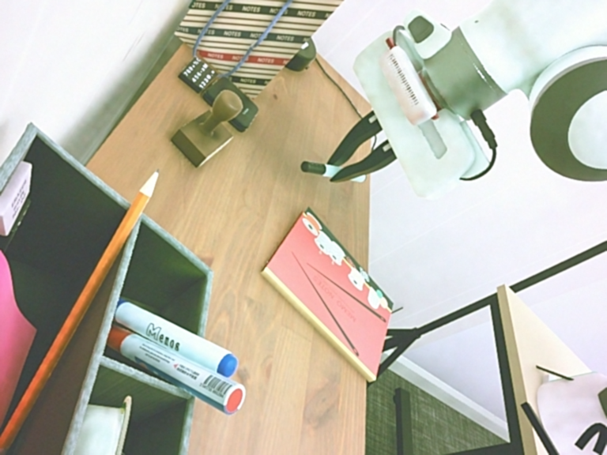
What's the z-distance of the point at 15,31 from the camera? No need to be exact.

About 15 cm.

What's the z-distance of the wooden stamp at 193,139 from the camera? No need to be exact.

Estimated at 45 cm.

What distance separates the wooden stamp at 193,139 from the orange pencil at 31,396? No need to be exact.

Straight line: 28 cm.

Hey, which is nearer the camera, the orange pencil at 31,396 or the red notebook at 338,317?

Looks like the orange pencil.

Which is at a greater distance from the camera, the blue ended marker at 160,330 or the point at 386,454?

The more distant is the point at 386,454.

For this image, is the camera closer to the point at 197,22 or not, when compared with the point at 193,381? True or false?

False

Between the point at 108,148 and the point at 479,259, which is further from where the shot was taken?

I think the point at 479,259.

